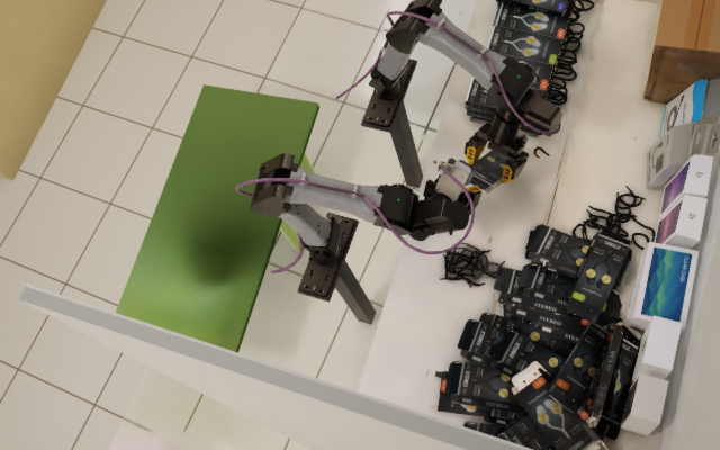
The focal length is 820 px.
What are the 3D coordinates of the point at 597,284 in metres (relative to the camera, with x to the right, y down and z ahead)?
(0.511, 0.127, 1.752)

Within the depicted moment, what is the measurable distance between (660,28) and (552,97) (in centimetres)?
30.3

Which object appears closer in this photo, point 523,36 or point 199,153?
point 523,36

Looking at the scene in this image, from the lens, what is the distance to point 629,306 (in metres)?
1.705

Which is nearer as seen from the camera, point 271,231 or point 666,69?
point 666,69

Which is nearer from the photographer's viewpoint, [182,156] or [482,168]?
[482,168]

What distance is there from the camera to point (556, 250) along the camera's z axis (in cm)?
182.0

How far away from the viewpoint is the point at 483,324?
1.757 m

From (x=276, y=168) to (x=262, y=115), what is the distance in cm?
80.4

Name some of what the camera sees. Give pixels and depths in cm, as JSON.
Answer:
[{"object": "white box", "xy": [639, 407], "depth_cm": 153.3}, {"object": "flat black box", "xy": [473, 336], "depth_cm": 174.9}]

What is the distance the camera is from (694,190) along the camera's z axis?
1675mm

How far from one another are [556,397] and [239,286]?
88.3 cm

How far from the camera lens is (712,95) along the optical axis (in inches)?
69.64

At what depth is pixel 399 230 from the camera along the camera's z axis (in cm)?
157.2

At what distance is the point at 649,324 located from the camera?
5.318ft

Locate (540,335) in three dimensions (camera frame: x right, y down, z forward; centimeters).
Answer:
(38.7, 23.7, 174.7)

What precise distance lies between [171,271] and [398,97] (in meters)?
0.761

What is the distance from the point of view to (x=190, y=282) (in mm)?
2160
